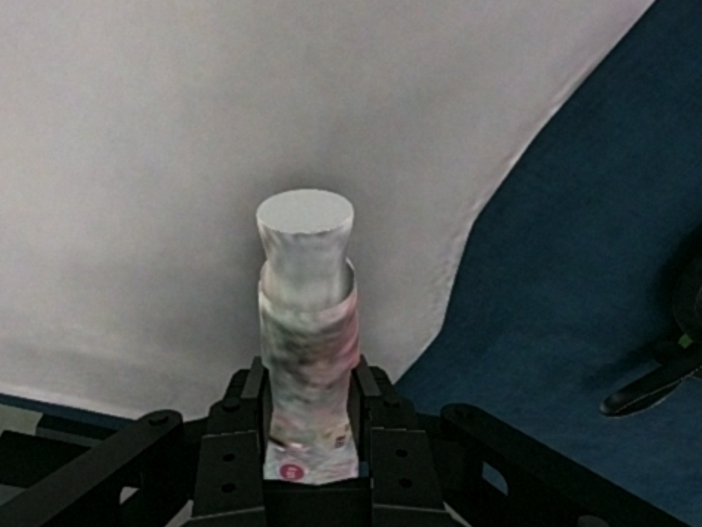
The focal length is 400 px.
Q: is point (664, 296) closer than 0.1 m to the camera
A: nope
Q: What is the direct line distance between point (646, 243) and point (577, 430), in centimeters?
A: 12.8
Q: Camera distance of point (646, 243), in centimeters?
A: 16.5
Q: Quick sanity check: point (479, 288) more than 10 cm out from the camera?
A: yep
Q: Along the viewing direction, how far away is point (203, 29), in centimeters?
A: 10.4
